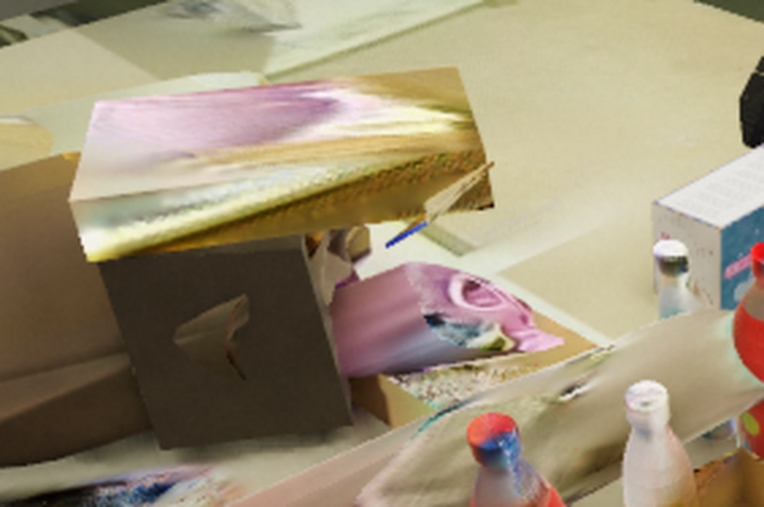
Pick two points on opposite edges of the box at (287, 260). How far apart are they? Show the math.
True size ≈ 30.1 cm
Edge pixels: (270, 84), (305, 430)
Apparent size = √((305 - 270)² + (430 - 84)²) = 348 px
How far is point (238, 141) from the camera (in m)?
1.130
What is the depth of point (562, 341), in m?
1.216
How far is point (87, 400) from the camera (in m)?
1.150
